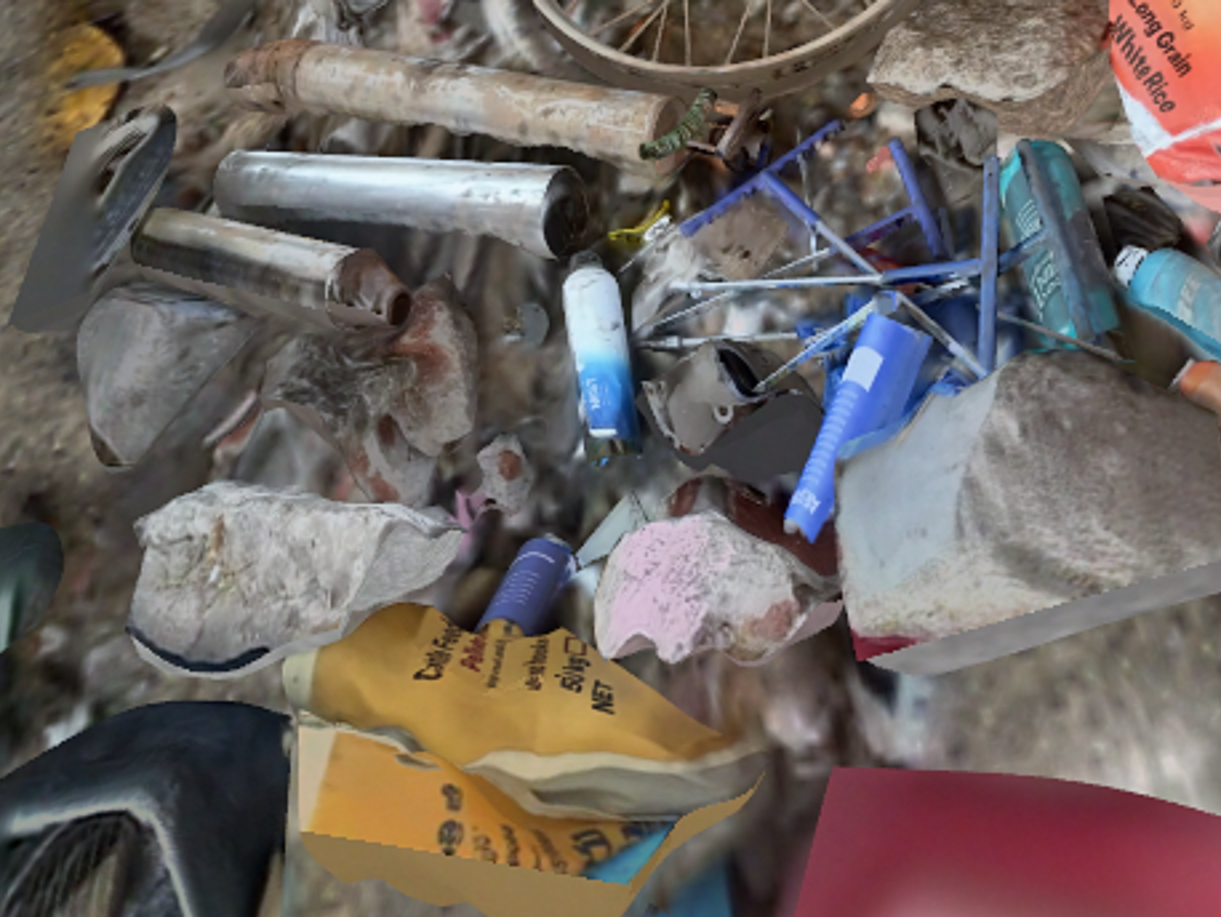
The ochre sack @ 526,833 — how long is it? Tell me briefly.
Around 348 mm long.
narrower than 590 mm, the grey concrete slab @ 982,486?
Yes.
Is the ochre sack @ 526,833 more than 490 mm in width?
No.
